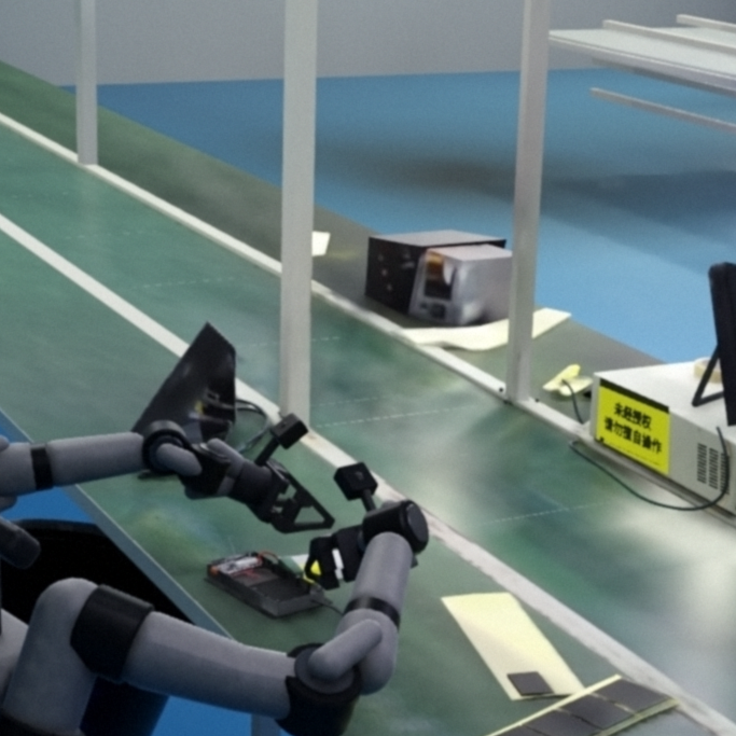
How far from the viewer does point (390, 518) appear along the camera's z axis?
7.174 ft

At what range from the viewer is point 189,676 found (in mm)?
1943

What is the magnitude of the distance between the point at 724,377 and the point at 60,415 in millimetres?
1143

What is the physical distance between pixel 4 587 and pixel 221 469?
3.028ft

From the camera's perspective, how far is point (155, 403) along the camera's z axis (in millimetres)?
3037

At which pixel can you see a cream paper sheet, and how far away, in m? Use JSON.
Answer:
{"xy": [512, 630], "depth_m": 2.464}

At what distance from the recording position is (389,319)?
3.967 m

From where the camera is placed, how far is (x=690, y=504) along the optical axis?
9.744 feet

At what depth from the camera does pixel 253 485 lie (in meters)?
2.550

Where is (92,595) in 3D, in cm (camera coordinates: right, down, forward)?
(-28.2, 23.3, 196.0)

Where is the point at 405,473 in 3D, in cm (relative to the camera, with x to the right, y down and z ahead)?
(6.1, 17.0, 307.7)

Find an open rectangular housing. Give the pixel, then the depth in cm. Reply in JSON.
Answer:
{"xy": [277, 580], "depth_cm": 259.0}

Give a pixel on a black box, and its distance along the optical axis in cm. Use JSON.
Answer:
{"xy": [392, 275], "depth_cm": 402.7}

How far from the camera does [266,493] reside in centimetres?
256.0

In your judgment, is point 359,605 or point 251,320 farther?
point 251,320

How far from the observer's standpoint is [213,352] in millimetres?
3172

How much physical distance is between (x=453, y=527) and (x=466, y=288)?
1126 millimetres

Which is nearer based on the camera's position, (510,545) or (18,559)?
(18,559)

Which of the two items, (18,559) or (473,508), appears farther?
(473,508)

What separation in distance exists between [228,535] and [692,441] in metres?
0.743
